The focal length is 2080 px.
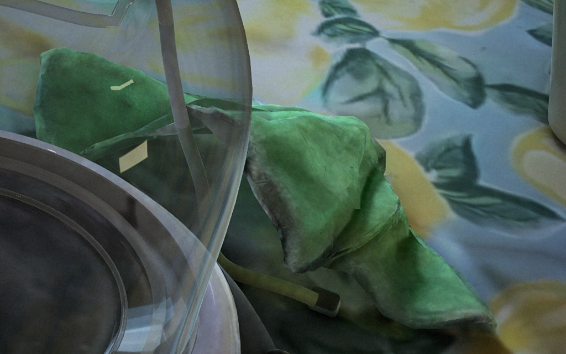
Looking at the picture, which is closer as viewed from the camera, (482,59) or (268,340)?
(268,340)

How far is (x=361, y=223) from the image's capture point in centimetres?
66.8

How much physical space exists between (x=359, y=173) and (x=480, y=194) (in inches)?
2.90

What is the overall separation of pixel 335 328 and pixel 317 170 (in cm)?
5.3

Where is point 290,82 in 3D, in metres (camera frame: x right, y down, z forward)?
(0.003, -0.036, 0.783)

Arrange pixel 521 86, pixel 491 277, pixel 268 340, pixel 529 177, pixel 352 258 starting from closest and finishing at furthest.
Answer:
pixel 268 340 < pixel 352 258 < pixel 491 277 < pixel 529 177 < pixel 521 86

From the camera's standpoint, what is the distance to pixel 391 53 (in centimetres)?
81.2

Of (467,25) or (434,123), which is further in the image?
(467,25)

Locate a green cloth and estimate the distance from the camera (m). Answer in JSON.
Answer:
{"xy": [325, 207], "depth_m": 0.653}

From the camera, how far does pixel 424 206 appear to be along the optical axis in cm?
73.6

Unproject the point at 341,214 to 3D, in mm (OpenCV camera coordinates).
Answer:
(19, 12, 664)

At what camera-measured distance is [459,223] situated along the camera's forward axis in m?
0.732

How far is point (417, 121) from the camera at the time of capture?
779mm

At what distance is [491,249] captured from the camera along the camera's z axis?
72.4cm

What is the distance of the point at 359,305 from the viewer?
2.251 ft

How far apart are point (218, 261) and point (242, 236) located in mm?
39

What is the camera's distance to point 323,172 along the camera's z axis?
2.186 feet

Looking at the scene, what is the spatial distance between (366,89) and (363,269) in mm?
144
